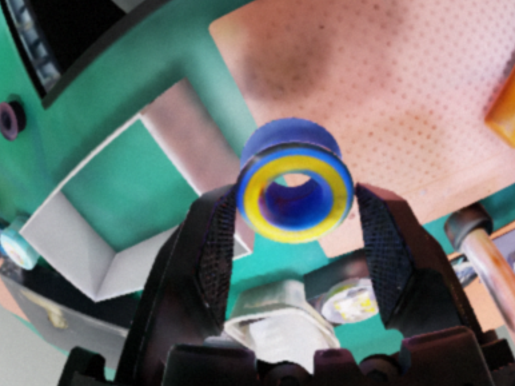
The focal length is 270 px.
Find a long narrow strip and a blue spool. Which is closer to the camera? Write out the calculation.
Long narrow strip: pixel (46, 66), depth ≈ 12.7 cm
Blue spool: pixel (270, 155), depth ≈ 8.9 cm
Compare the depths: 8.9 < 12.7
Answer: blue spool
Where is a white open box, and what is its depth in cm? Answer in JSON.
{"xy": [56, 242], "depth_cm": 15.6}
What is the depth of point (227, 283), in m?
0.076
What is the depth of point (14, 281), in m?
0.186
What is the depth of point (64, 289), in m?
0.216
